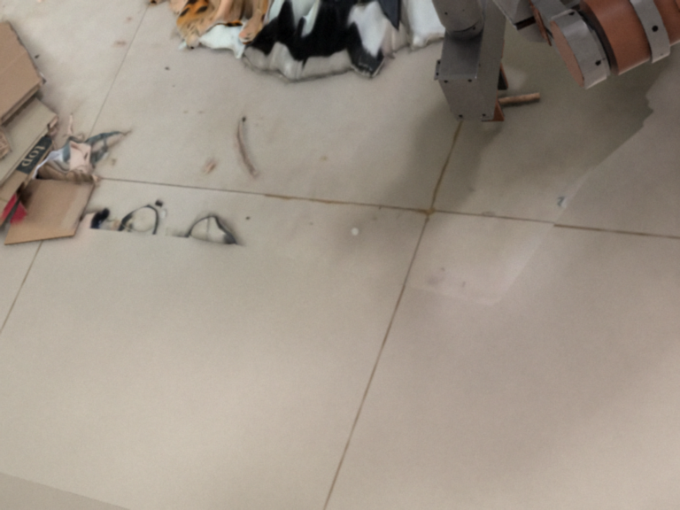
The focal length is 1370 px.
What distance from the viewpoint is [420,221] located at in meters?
1.620

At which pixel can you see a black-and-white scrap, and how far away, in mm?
(290, 57), 1816 mm

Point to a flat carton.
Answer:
(40, 210)

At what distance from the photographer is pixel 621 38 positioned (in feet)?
3.608

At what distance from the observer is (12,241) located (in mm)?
1948

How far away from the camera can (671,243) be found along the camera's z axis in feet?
4.745

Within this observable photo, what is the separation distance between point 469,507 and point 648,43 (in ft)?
1.790

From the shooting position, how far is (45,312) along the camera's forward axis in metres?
1.855

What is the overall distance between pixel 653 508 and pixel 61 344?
2.759 feet

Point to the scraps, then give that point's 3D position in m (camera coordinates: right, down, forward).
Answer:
[65,158], at (-0.393, -0.139, 1.955)

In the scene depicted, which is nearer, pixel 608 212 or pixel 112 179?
pixel 608 212

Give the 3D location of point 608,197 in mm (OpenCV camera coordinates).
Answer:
(297, -64, 1511)

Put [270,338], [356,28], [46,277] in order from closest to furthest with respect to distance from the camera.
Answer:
[270,338]
[356,28]
[46,277]

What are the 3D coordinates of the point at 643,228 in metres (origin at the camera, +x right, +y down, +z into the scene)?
(0.326, -0.028, 1.471)

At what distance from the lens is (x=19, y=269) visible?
192.0cm

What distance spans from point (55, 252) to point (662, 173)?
85.6cm

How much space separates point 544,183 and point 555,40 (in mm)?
421

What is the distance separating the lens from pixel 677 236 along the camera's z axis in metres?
1.447

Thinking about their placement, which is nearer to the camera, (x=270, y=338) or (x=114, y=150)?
(x=270, y=338)

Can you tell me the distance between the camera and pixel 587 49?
110.2 centimetres
